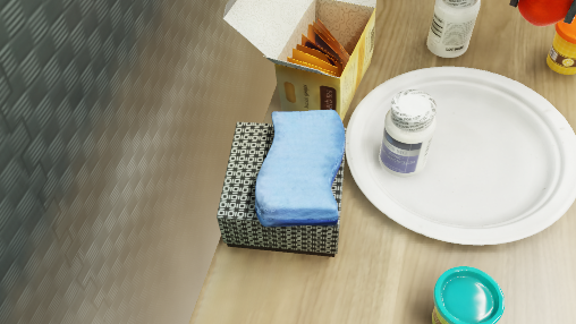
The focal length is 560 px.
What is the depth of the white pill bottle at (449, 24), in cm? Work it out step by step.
Actual size ≈ 4.4 cm
Endpoints: (432, 21), (472, 30)
Apparent size = √((472 − 432)² + (30 − 21)²) = 41 px
Distance = focal length × actual size / apparent size = 560 × 4.4 / 41 = 60.1 cm
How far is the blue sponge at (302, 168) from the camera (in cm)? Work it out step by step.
Actual size ≈ 6.9 cm
Endpoints: (260, 168), (339, 168)
Apparent size = 339 − 260 = 79 px
Distance = focal length × actual size / apparent size = 560 × 6.9 / 79 = 48.9 cm
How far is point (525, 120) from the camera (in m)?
0.58
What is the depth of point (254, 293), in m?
0.51
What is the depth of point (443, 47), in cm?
63.8
